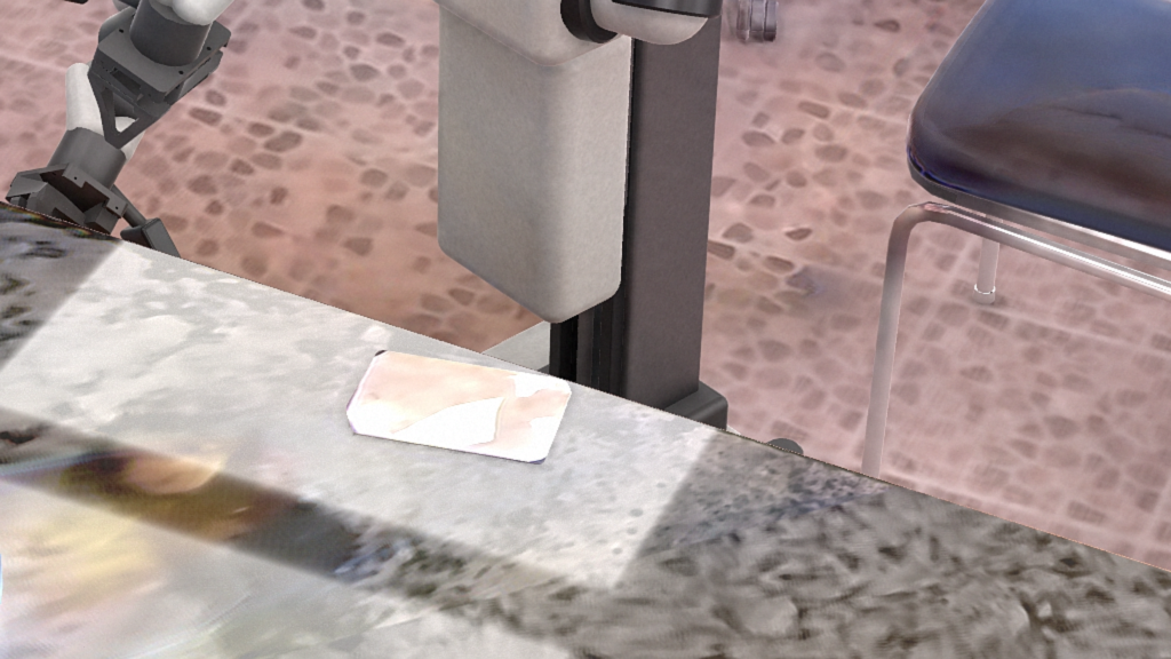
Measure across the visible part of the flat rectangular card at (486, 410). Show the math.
True size ≈ 15.2 cm
Edges: (355, 389), (559, 423)
Size in pixels = √((559 - 355)² + (423 - 389)²) = 207 px
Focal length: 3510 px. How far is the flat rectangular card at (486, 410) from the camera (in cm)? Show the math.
Distance from the camera = focal length · true size / size in pixels = 3510 · 15.2 / 207 = 257.7 cm
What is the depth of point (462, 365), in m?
2.58
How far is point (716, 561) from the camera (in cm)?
241.6
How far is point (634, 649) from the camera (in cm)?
234.0
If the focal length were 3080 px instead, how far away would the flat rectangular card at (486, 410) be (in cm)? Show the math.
Distance from the camera = focal length · true size / size in pixels = 3080 · 15.2 / 207 = 226.2 cm
